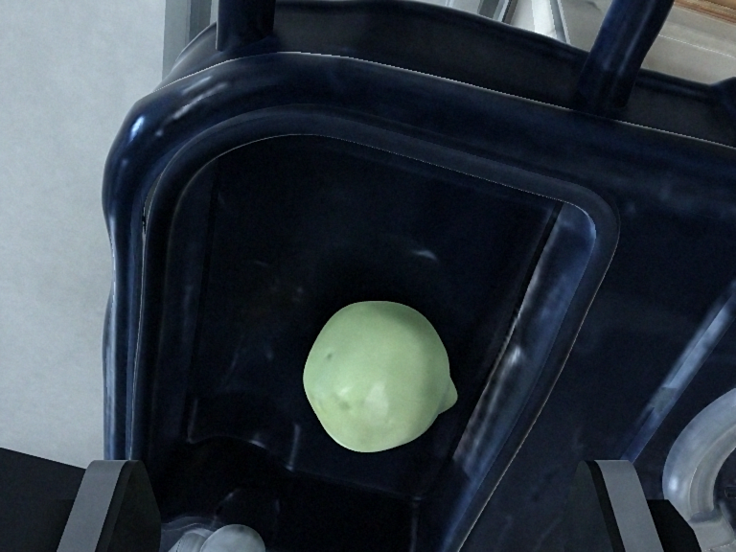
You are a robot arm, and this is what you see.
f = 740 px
<question>What is the distance between the camera and point <455, 252>? Roughly is fine. Answer in a sentence.</question>
<answer>Its depth is about 18 cm.</answer>
<question>I want the depth gap: how far behind the green fruit at <391, 393> is point <481, 428>? Roughly is fine. Tell me briefly.</question>
<answer>3 cm behind.</answer>
<question>depth of point <675, 335>
Roughly is fine. Answer in a sentence.</question>
<answer>The depth is 15 cm.</answer>
<question>Where along the depth axis is point <401, 316>, counting from the camera? Roughly is fine. Tell me briefly.</question>
<answer>About 17 cm.</answer>
<question>How far would I have to move to get from point <302, 291> to the green fruit at <391, 393> in a straight line? Roughly is fine. Tell me briefly.</question>
<answer>Best guess: 4 cm.</answer>
<question>What's the length of the vector from point <675, 335> to point <401, 316>? Roughly is fine. Tell me briefly.</question>
<answer>Best guess: 6 cm.</answer>
<question>Between point <376, 252> and point <408, 69>, which is at greater depth? Answer in a sentence.</question>
<answer>It would be point <376, 252>.</answer>
<question>Find the distance between point <481, 428> and point <455, 252>. Roughly is fine. Tell me briefly.</question>
<answer>Close to 5 cm.</answer>
